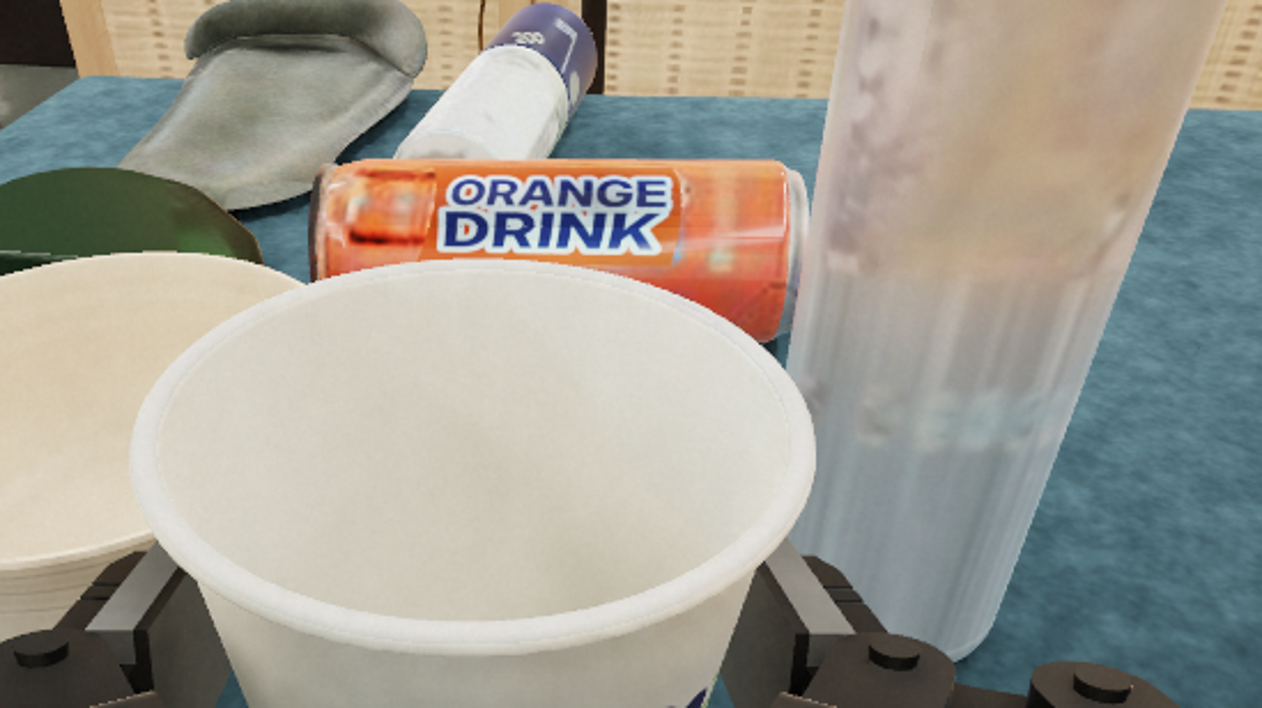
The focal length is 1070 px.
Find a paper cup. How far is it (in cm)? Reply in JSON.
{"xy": [391, 527], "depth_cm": 17.0}
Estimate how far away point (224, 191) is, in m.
0.425
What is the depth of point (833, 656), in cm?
10.8
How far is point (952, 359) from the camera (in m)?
0.185
